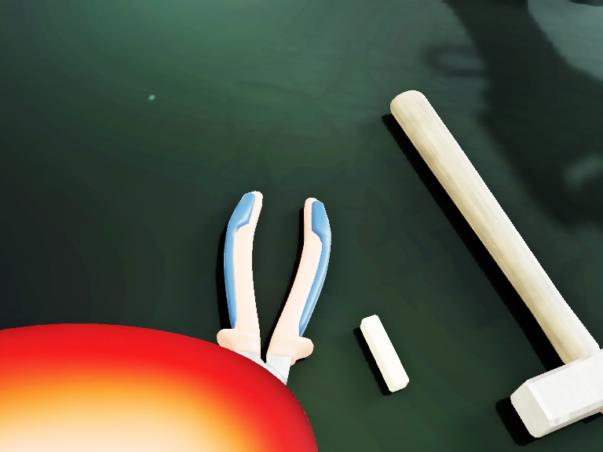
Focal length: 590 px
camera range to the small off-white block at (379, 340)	30.4 cm.
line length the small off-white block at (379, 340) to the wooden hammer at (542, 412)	8.3 cm.
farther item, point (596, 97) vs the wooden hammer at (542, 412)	Point (596, 97).
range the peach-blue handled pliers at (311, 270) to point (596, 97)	27.9 cm.
